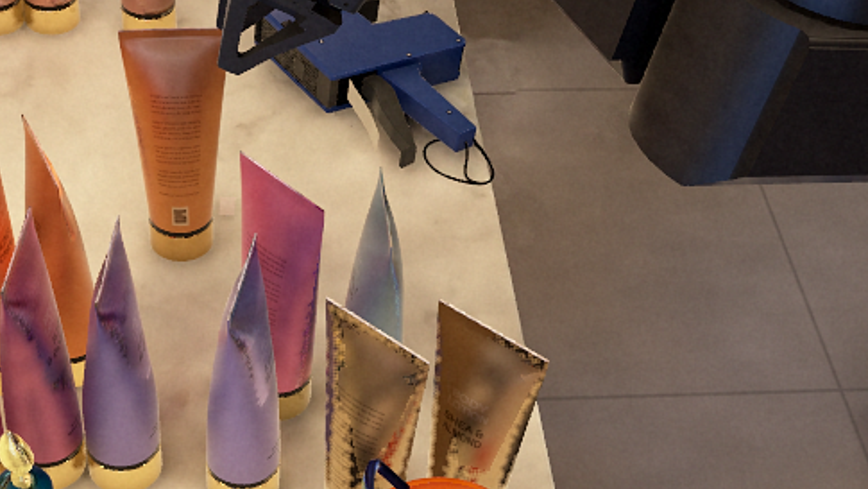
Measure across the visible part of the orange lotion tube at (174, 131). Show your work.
Actual size ≈ 5.9 cm
Edges: (136, 135), (219, 127)
Size in the image = sqrt((219 - 136)^2 + (135 - 127)^2) = 83 px
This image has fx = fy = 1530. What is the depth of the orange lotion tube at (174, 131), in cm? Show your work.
Depth = focal length * actual size / size in the image = 1530 * 5.9 / 83 = 108.8 cm
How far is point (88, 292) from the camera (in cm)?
99.9
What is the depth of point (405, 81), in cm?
126.4
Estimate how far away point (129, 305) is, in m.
0.889
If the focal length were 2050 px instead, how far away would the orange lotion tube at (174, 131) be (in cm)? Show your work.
Depth = focal length * actual size / size in the image = 2050 * 5.9 / 83 = 145.7 cm
